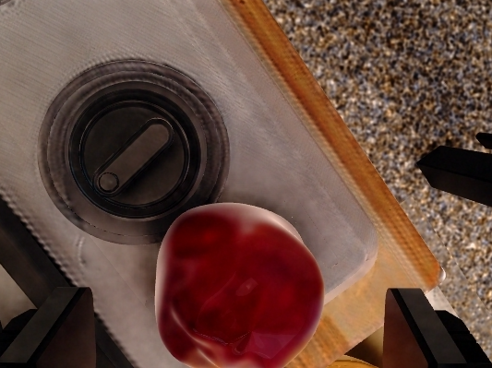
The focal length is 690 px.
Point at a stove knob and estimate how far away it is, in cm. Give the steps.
Pixel: (116, 168)
Opposite edges: (64, 151), (206, 151)
Span in pixels = 206 - 64 = 142 px
True span ~ 3.5 cm
Depth = focal length * true span / span in pixels = 690 * 3.5 / 142 = 17.0 cm
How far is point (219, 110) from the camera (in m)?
0.185
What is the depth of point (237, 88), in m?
0.185
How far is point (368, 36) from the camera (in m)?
0.738
